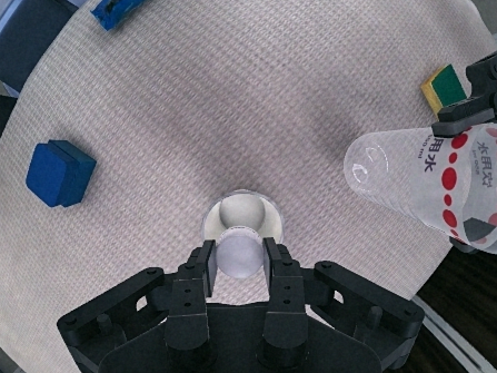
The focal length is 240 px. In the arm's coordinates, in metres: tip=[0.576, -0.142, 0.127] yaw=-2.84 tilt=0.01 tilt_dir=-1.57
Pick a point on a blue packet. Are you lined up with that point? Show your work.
Blue packet: at (108, 10)
Where the gripper would land: (239, 212)
Offset right in the picture: about -0.150 m
Offset up in the picture: about 0.263 m
Picture right, in the arm's axes = (cos(yaw), sin(yaw)) = (cos(-2.84), sin(-2.84)) = (-0.955, -0.297)
Picture up, in the arm's axes = (-sin(yaw), cos(yaw)) = (0.297, -0.955)
Move = offset right * picture right + offset up * picture up = -0.150 * (-0.955, -0.297) + 0.263 * (0.297, -0.955) = (0.221, -0.207) m
Goal = tip + move = (0.576, -0.142) + (0.221, -0.207) = (0.797, -0.349) m
Distance to move = sqrt(0.221^2 + (-0.207)^2) = 0.303 m
Lined up (within 0.02 m)? 0.303 >= 0.02, so no
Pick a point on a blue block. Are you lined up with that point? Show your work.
Blue block: at (70, 178)
Where the gripper would land: (239, 212)
Offset right in the picture: about -0.189 m
Offset up in the picture: about 0.053 m
Picture right, in the arm's axes = (cos(yaw), sin(yaw)) = (cos(-2.84), sin(-2.84)) = (-0.955, -0.297)
Picture up, in the arm's axes = (-sin(yaw), cos(yaw)) = (0.297, -0.955)
Move = offset right * picture right + offset up * picture up = -0.189 * (-0.955, -0.297) + 0.053 * (0.297, -0.955) = (0.196, 0.006) m
Goal = tip + move = (0.576, -0.142) + (0.196, 0.006) = (0.772, -0.136) m
Distance to move = sqrt(0.196^2 + 0.006^2) = 0.196 m
Lined up (within 0.02 m)? 0.196 >= 0.02, so no
